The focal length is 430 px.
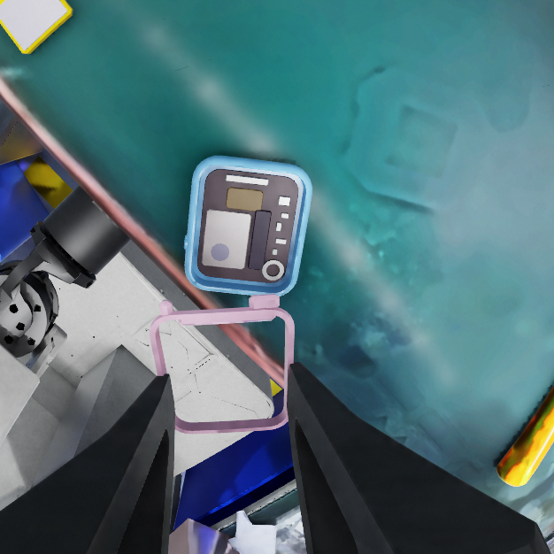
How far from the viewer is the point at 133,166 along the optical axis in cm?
13.7

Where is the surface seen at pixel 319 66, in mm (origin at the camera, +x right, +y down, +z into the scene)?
(15, -69, 131)

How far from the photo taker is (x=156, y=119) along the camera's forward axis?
0.433 feet

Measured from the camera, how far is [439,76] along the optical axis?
0.135m

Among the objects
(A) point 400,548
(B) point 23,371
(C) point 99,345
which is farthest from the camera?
(C) point 99,345

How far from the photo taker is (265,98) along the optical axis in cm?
13.3

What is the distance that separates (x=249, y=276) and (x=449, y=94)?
0.098m

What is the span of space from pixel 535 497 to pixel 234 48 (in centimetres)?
32.8

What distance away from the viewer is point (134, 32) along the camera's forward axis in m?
0.120

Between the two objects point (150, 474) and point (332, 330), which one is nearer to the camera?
point (150, 474)

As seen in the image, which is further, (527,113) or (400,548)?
(527,113)

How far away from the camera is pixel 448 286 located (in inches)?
6.61

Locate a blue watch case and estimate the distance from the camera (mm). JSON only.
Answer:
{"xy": [243, 245], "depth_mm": 145}

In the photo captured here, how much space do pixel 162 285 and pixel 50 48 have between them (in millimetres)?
626

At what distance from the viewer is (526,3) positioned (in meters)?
0.126

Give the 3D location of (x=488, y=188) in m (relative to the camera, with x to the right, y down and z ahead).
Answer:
(0.083, -0.033, 0.154)

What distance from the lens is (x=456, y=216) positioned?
15.6cm

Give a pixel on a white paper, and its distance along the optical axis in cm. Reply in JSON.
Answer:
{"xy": [254, 537], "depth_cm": 78.0}
